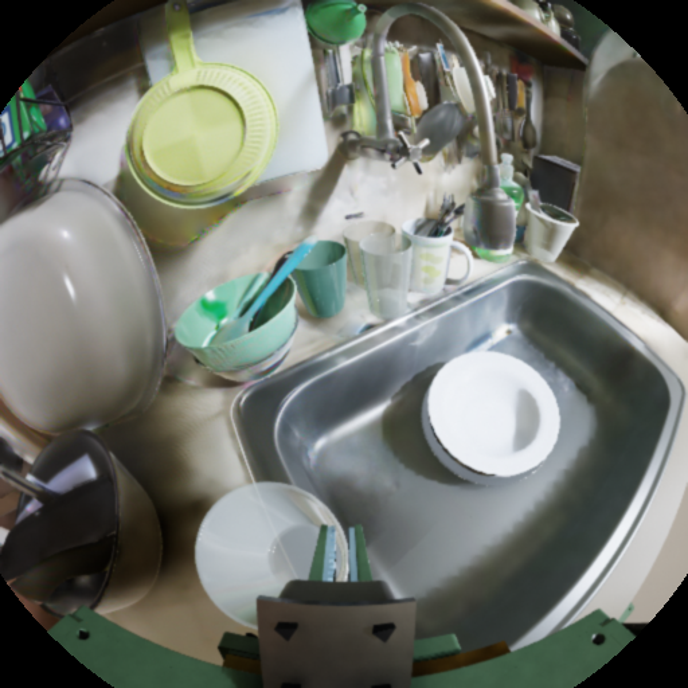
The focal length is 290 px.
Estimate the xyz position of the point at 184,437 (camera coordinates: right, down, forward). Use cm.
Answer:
(-20.0, 11.7, 30.6)

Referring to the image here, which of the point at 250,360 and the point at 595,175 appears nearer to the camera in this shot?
the point at 250,360

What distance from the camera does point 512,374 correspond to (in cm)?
39.4

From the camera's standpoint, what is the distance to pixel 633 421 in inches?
12.13

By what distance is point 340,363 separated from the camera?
36.3 cm

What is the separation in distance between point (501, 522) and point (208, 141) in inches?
21.99

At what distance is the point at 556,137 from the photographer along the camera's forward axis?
0.489 meters

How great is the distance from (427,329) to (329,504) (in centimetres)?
28.3

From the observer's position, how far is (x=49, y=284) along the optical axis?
166 mm

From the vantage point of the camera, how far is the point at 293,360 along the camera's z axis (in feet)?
1.235

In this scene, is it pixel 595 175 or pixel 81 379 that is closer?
pixel 81 379

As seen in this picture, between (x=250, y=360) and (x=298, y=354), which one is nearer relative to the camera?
(x=250, y=360)

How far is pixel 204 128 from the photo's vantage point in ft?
0.629

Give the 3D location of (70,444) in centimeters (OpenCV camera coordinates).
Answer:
(-32.5, 11.9, 21.2)

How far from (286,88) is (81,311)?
337mm

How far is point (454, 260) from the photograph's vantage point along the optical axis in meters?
0.512

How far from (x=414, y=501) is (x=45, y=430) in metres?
0.499
